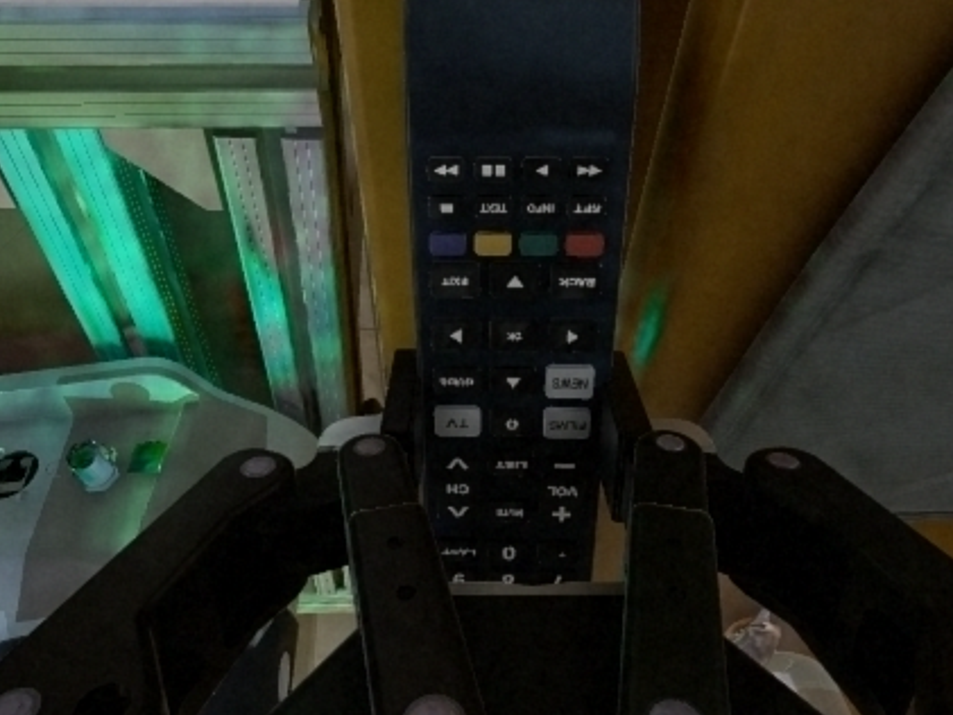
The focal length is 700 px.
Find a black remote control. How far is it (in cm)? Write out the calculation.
Position in the image: (494, 270)
Opposite edges: (411, 285), (619, 285)
Size in the image = 619 - 411 = 208 px
True size ≈ 4.2 cm
Distance from the camera = focal length × true size / size in the image = 700 × 4.2 / 208 = 14.1 cm
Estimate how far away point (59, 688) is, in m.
0.081
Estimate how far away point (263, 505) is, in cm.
11.3
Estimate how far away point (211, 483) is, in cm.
11.5
